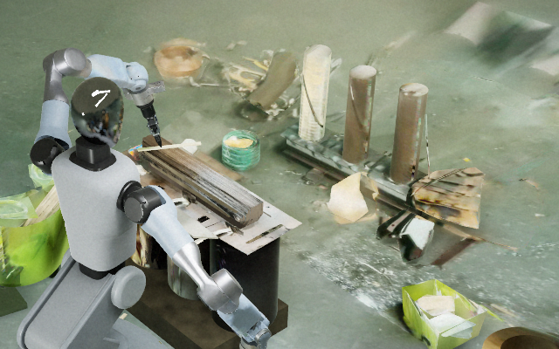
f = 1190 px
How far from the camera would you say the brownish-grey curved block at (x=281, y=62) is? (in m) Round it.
6.0 metres.
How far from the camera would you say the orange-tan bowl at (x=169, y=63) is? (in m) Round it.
6.4 metres.
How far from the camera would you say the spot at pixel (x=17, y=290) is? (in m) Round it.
4.7 metres.
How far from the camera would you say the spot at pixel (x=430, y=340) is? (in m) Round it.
4.5 metres.
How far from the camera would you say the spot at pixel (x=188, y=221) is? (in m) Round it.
4.3 metres.
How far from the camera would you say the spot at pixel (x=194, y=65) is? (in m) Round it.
6.4 metres.
